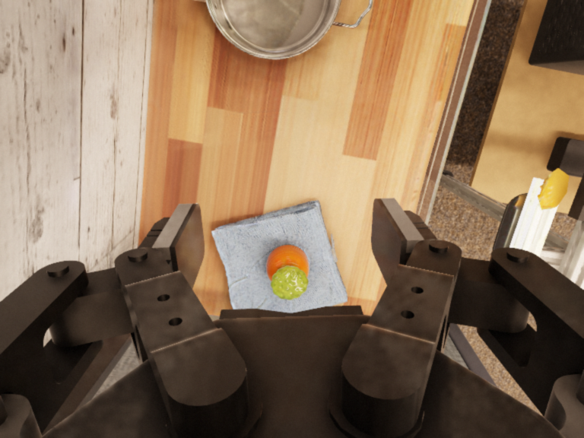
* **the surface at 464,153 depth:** 899 millimeters
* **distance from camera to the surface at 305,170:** 366 millimeters
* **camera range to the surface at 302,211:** 366 millimeters
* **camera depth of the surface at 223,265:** 391 millimeters
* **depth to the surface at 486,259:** 974 millimeters
